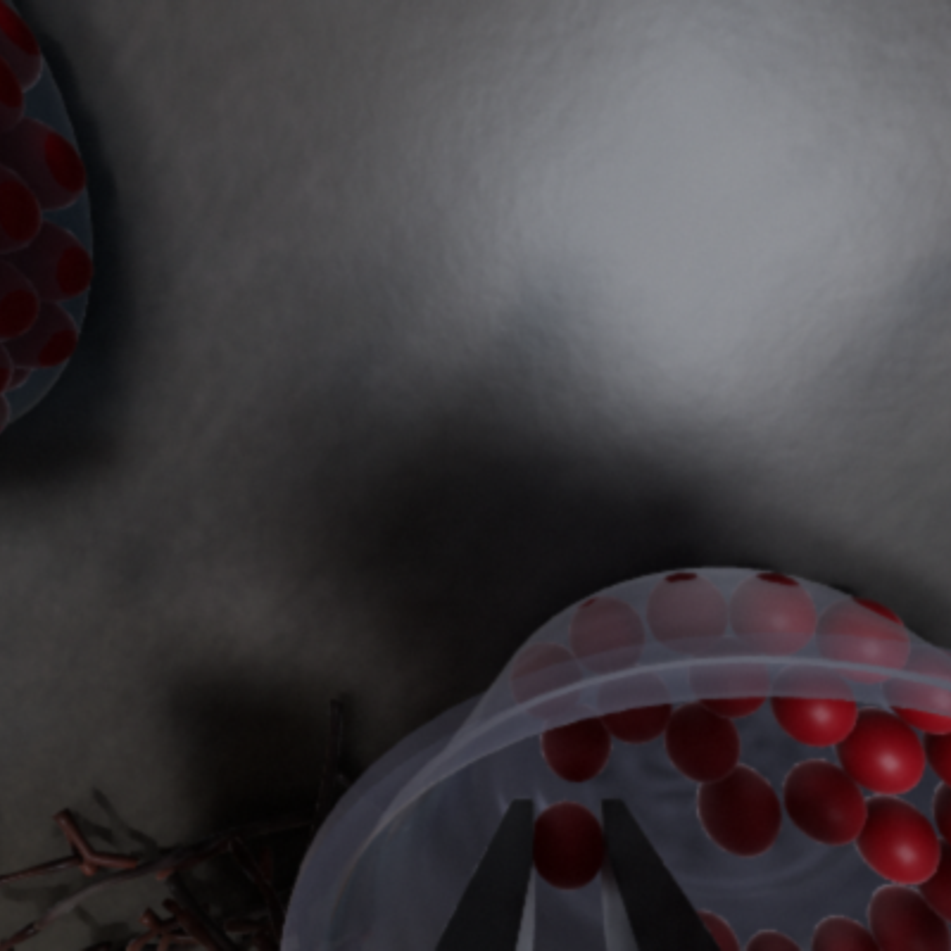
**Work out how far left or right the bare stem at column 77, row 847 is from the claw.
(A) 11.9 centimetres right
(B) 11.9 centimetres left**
B

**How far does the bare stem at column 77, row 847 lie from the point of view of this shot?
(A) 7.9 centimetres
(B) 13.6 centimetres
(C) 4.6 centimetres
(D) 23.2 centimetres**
B

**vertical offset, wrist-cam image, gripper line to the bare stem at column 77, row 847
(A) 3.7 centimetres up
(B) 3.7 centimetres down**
B

